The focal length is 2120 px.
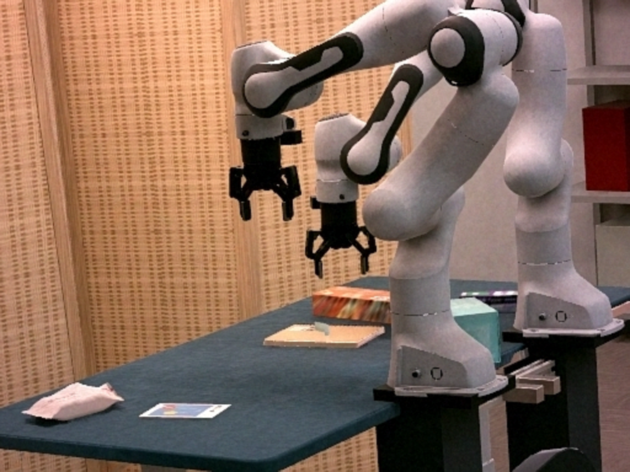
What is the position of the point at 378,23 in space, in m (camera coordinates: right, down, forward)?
(0.112, -0.376, 3.767)

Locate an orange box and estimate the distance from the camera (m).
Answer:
[368,306], 4.563 m

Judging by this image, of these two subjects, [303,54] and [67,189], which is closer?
[303,54]

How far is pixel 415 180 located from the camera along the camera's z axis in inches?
147.75

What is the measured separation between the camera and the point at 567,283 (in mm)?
4239

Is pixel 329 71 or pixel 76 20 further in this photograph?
pixel 76 20

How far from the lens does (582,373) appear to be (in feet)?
14.097

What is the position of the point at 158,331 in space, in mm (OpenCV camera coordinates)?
(-399, 243, 5407)

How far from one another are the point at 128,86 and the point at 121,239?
0.392 m

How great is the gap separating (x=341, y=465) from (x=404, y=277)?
172.5 cm

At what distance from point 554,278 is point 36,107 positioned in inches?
51.83

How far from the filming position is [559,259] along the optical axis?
4.246 metres

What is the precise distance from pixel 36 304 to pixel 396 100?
1125 millimetres

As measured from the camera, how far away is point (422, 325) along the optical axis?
3.829 metres

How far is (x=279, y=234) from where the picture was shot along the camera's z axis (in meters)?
5.318

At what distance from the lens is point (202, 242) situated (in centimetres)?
531.7

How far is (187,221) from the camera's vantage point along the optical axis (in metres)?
5.323

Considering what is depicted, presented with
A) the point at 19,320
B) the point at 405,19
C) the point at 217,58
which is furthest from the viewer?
the point at 217,58

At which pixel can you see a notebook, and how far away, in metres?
[350, 332], 4.417 metres
